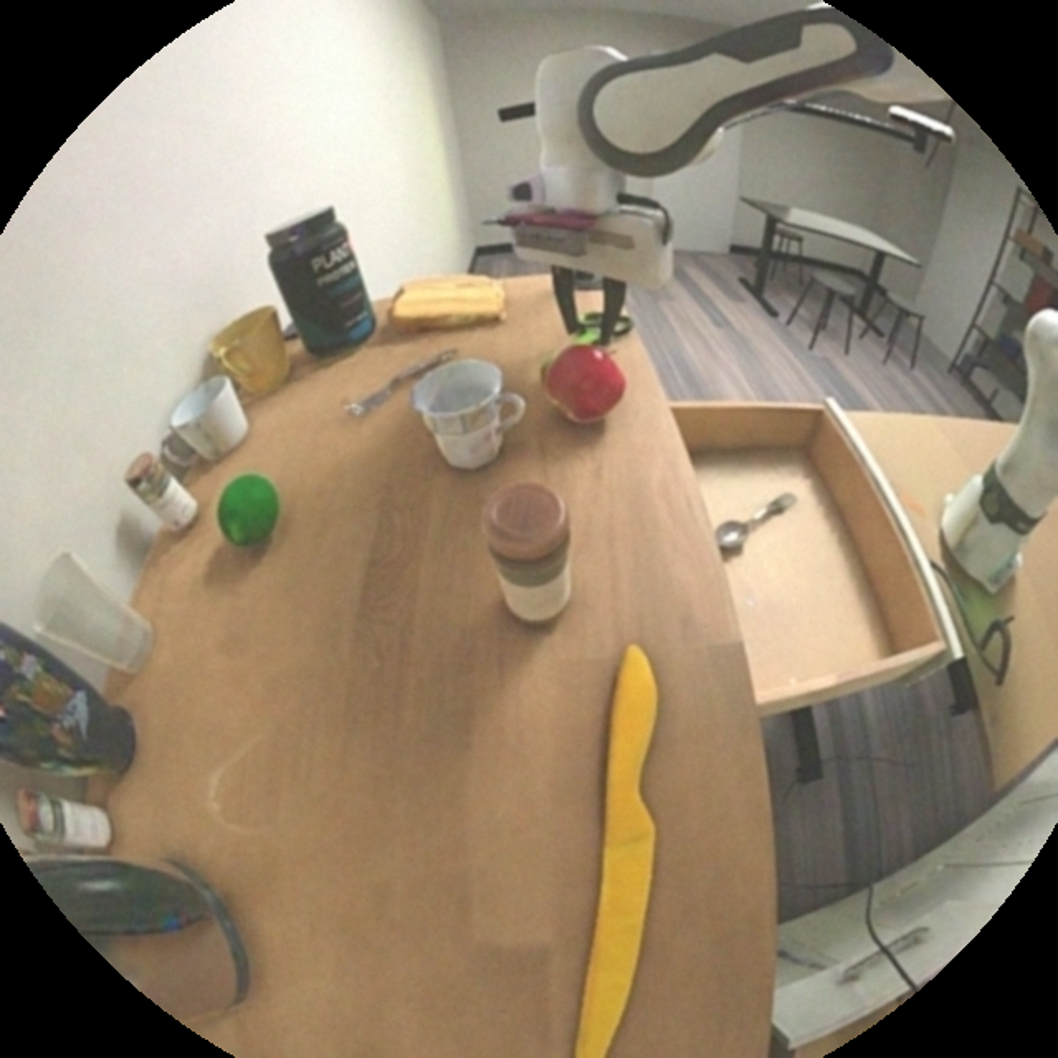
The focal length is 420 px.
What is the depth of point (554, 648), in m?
0.292
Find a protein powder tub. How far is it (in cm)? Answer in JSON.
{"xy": [311, 293], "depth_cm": 47.7}
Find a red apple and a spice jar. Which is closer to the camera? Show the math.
Red apple: pixel (579, 369), depth ≈ 36.2 cm
Spice jar: pixel (146, 471), depth ≈ 32.1 cm
Depths: 32.1 < 36.2
Closer to the camera: spice jar
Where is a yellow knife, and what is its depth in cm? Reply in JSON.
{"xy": [627, 873], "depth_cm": 19.1}
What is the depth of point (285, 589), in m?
0.341
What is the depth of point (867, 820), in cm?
75.4
